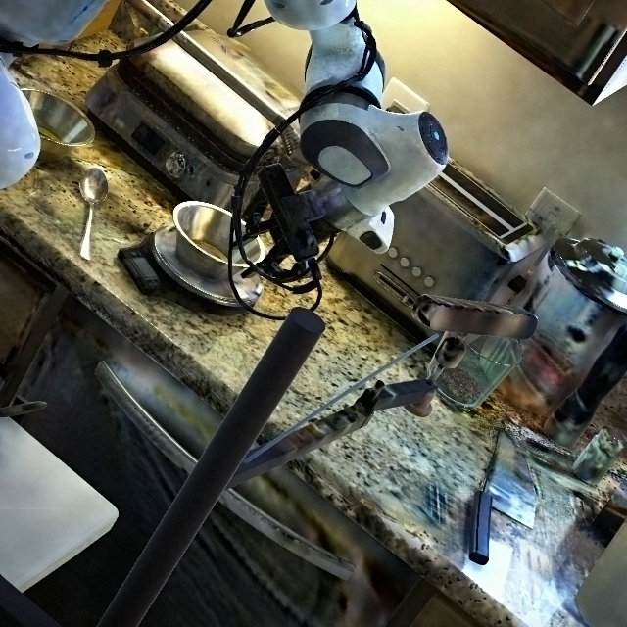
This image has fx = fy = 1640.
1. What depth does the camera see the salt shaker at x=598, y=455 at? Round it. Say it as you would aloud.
Two hundred thirty-four centimetres
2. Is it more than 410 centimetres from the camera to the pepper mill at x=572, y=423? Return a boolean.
False
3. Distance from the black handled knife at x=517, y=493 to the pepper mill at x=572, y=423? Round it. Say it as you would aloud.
Nineteen centimetres
